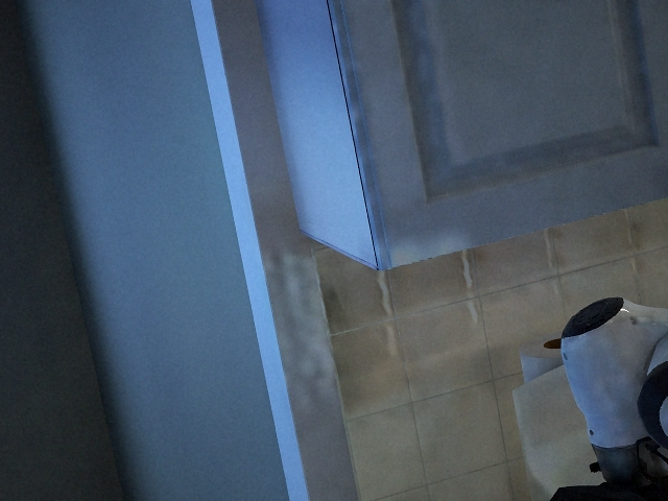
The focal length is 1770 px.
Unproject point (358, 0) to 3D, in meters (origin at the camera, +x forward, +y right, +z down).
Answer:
(1.799, 0.025, -0.254)

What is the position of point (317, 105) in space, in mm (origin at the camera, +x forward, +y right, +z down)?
(1937, -18, -158)

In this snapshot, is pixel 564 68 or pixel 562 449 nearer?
pixel 564 68

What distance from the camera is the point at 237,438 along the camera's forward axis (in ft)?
8.40

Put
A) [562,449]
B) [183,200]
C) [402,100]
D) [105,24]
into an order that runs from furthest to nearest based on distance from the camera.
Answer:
[105,24] → [183,200] → [562,449] → [402,100]

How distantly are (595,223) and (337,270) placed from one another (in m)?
0.35

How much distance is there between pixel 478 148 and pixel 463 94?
0.197ft

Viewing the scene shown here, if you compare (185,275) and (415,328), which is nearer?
(415,328)

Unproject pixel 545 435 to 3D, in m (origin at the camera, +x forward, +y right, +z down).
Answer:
(2.111, 0.252, 0.221)

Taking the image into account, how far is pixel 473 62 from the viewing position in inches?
72.70

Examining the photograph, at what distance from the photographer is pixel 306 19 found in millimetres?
1897

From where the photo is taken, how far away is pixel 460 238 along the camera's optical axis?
1.87 meters

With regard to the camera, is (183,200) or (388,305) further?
(183,200)

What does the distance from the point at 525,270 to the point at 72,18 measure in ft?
3.80

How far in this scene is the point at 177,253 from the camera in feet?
8.72

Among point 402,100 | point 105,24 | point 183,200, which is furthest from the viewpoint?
point 105,24

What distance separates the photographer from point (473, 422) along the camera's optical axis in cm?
225.5

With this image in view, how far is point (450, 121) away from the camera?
72.78 inches

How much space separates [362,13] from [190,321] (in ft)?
3.24

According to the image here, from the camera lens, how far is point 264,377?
7.524 ft

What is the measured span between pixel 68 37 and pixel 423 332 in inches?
47.72

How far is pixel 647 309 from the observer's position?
1.75m

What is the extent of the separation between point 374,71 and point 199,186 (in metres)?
0.63
